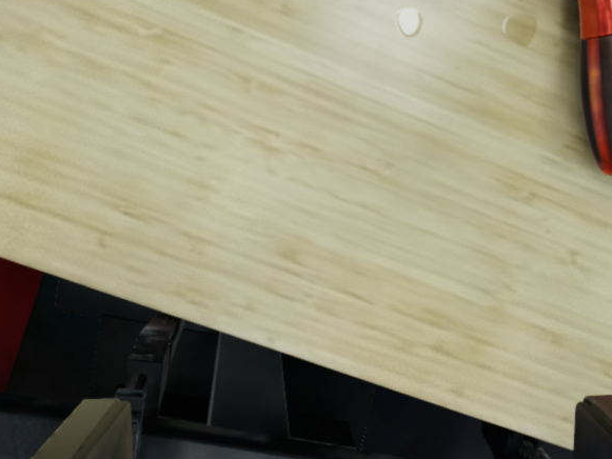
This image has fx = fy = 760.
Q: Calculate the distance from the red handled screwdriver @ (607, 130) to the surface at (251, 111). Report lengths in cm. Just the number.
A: 17.7
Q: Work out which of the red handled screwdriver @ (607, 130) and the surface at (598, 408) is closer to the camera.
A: surface at (598, 408)
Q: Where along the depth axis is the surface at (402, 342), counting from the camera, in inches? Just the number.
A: 16.5
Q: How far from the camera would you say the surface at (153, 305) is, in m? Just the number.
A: 0.403
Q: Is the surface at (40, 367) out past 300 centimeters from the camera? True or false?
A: False.
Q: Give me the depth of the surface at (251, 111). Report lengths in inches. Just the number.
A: 15.2
